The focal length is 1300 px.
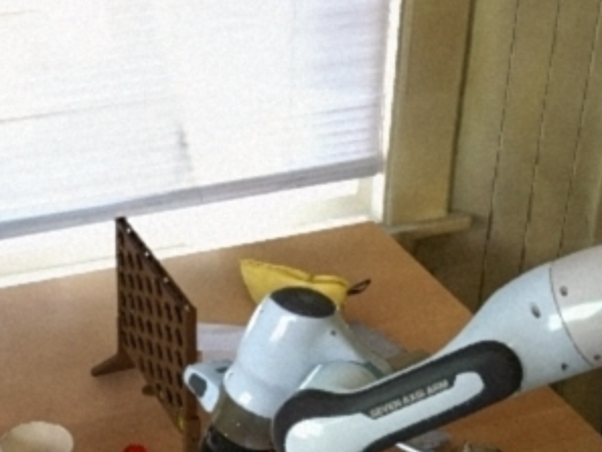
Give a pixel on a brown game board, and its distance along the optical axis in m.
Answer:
(161, 331), 1.647 m

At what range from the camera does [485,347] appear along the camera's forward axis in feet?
4.009

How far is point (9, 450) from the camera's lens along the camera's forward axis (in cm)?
151.1

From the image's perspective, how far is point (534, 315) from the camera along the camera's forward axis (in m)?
1.234

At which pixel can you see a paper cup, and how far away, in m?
(31,444), 1.534 m

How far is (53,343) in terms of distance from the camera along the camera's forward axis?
6.173 ft

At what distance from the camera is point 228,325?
1.941 m

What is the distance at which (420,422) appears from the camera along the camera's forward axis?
4.080 ft

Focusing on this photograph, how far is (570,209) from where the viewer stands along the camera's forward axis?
8.242 feet

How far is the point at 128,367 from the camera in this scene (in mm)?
1827
